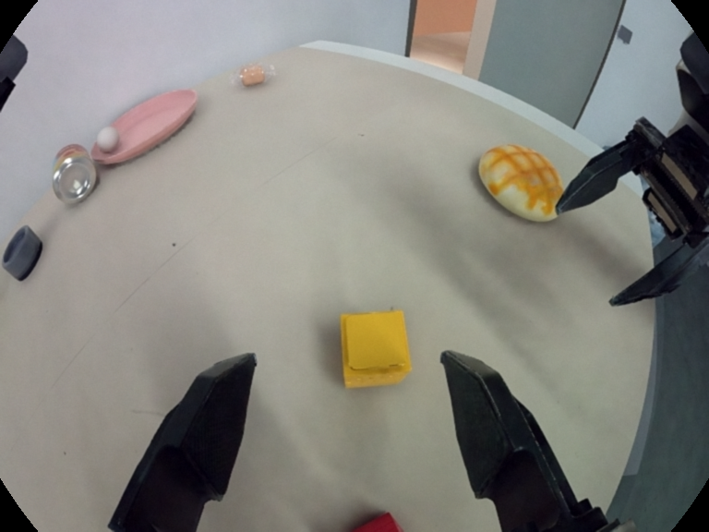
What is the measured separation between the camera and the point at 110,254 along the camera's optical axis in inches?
8.09

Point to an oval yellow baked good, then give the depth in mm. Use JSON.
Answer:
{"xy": [515, 164], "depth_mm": 219}

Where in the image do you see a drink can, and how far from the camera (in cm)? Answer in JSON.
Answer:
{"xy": [66, 168], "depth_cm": 20.7}

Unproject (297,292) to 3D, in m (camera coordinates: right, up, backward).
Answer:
(-0.038, -0.018, -0.190)

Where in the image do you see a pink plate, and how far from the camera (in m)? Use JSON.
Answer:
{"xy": [142, 121], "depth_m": 0.352}

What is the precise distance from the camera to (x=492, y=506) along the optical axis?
0.367 feet

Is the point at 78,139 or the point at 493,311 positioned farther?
the point at 78,139

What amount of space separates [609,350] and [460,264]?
15.5 centimetres

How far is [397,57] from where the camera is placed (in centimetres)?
48.4

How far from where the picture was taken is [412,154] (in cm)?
27.7

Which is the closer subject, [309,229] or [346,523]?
[346,523]

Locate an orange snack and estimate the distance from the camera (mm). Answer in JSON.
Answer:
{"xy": [245, 74], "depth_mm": 369}

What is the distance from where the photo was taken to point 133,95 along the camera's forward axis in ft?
1.108

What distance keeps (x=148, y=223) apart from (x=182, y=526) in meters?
0.267

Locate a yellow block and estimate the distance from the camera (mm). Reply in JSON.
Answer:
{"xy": [367, 357], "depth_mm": 124}

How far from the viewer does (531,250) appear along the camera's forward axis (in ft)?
0.698

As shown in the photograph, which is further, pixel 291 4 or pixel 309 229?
pixel 291 4

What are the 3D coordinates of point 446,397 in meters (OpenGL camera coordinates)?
(0.055, -0.079, -0.152)

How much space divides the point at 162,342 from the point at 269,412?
0.309ft

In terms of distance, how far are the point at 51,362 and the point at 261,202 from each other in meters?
0.260

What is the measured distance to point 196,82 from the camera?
1.400 feet

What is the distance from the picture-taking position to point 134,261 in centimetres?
20.1
